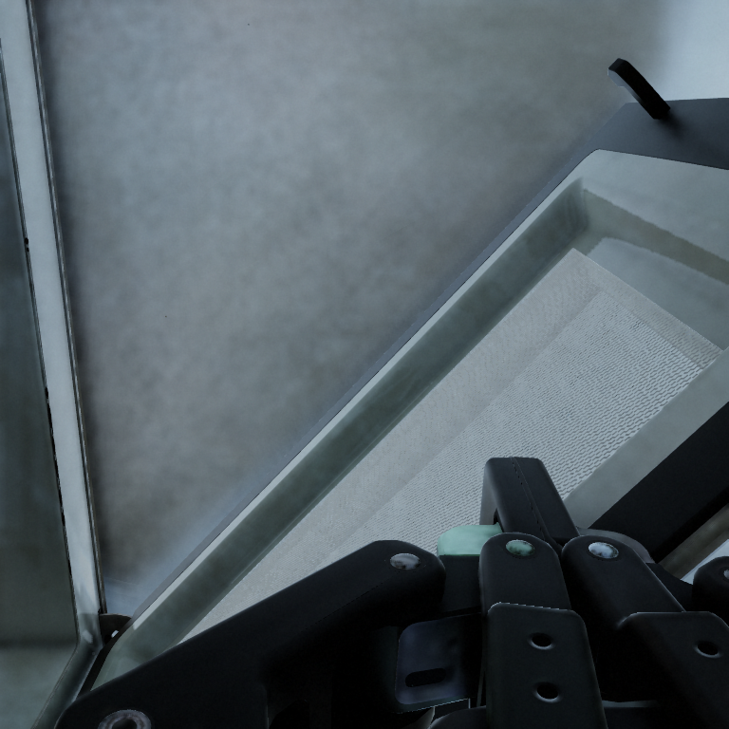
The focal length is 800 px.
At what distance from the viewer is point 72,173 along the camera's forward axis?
16.65 inches

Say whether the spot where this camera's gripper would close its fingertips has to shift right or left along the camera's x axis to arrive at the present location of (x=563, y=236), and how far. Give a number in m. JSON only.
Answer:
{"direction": "right", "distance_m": 0.058}

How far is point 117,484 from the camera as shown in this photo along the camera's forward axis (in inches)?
18.74

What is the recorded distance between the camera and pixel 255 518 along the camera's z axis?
0.410 meters

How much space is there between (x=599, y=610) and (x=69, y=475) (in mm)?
375

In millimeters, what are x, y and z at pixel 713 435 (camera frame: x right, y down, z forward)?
(66, 13, 153)

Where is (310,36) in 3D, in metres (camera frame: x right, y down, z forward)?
(-0.027, -0.164, 0.401)

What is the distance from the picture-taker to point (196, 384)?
45.6 centimetres

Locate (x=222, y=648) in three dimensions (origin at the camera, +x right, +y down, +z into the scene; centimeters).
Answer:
(-1.7, 3.4, 9.6)

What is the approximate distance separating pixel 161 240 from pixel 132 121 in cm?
6.3

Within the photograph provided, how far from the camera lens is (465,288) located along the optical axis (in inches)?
15.13

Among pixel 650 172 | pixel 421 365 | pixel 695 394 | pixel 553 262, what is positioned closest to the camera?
pixel 695 394

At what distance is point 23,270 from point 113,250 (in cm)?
6.1

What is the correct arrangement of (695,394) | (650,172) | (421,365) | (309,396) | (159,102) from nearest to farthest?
(695,394) < (650,172) < (421,365) < (159,102) < (309,396)

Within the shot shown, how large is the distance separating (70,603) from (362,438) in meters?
0.191

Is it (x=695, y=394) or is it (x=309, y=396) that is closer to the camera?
(x=695, y=394)

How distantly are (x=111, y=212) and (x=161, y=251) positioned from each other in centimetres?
3.3

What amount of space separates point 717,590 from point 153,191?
1.218 ft

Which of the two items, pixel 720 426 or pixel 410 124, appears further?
pixel 410 124

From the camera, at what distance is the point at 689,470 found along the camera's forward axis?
15.1 centimetres

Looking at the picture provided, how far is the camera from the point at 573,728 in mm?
80

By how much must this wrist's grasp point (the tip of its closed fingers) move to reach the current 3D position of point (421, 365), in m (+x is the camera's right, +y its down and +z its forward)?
(-0.003, -0.028, 0.212)

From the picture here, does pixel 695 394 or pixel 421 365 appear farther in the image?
pixel 421 365

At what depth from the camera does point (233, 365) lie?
0.453 meters

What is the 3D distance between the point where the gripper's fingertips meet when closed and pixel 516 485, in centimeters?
1.9

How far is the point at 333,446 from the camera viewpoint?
0.396 m

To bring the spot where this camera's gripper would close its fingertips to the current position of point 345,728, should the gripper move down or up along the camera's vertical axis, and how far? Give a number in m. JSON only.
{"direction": "down", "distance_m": 0.024}
